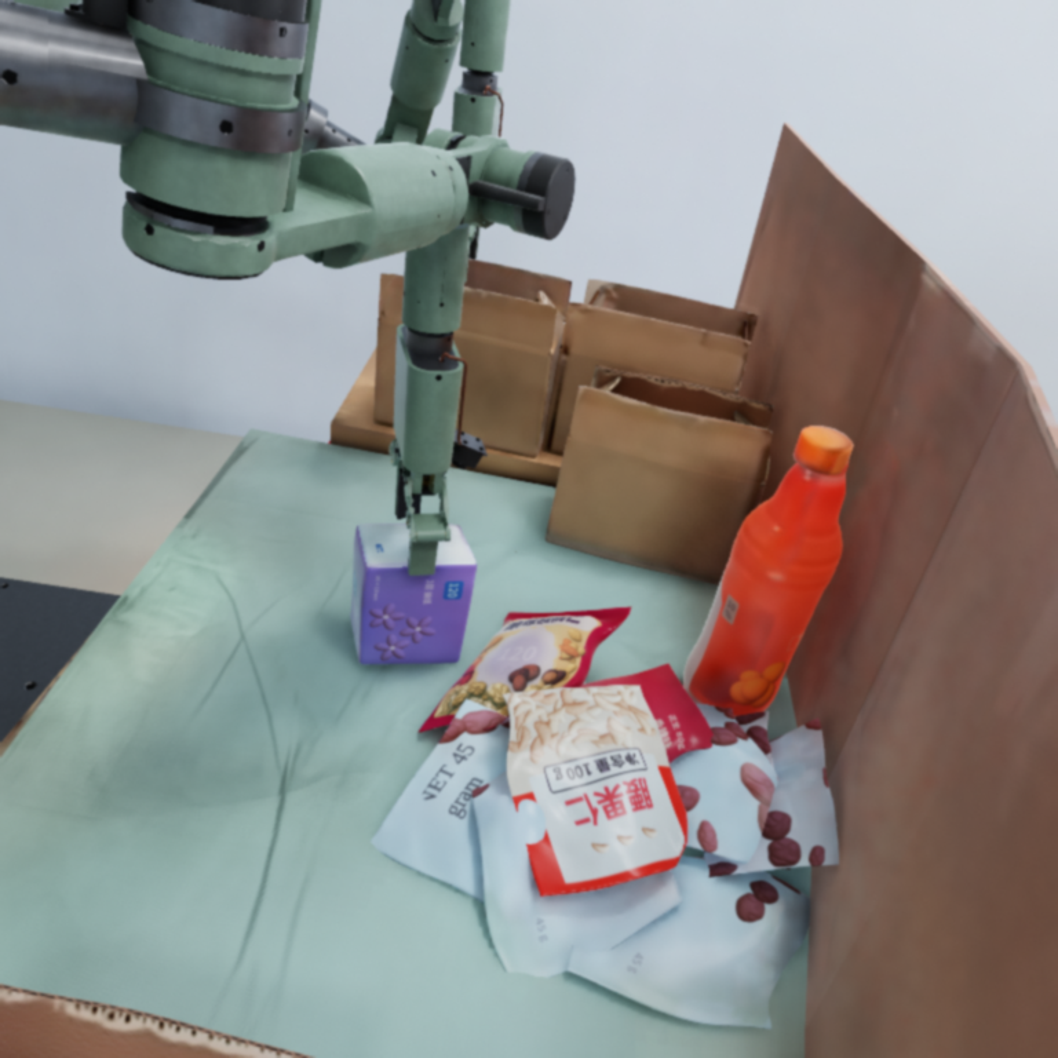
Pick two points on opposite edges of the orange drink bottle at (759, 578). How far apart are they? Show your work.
True size ≈ 8.4 cm
Endpoints: (726, 565), (818, 601)
Apparent size = √((818 − 726)² + (601 − 565)²) = 99 px
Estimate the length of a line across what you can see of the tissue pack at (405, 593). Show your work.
True size ≈ 11.9 cm
Endpoints: (351, 592), (472, 596)
Apparent size = √((472 − 351)² + (596 − 592)²) = 121 px
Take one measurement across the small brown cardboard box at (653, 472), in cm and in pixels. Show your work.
True size ≈ 21.9 cm
Endpoints: (563, 451), (761, 497)
Apparent size = √((761 − 563)² + (497 − 451)²) = 203 px
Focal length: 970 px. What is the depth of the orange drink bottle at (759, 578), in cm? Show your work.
Distance = focal length × true size ÷ apparent size = 970 × 8.4 ÷ 99 = 82.3 cm
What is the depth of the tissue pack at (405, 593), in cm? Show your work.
Distance = focal length × true size ÷ apparent size = 970 × 11.9 ÷ 121 = 95.4 cm
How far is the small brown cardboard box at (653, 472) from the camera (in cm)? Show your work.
Distance = focal length × true size ÷ apparent size = 970 × 21.9 ÷ 203 = 104.6 cm
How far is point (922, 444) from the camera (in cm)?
73.5
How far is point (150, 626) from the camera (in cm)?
91.7
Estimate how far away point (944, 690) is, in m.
0.576
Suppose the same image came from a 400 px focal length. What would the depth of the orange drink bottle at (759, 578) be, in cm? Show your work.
Distance = focal length × true size ÷ apparent size = 400 × 8.4 ÷ 99 = 33.9 cm
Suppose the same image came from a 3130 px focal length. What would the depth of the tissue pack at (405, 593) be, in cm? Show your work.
Distance = focal length × true size ÷ apparent size = 3130 × 11.9 ÷ 121 = 307.8 cm
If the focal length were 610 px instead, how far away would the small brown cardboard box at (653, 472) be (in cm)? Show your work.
Distance = focal length × true size ÷ apparent size = 610 × 21.9 ÷ 203 = 65.8 cm
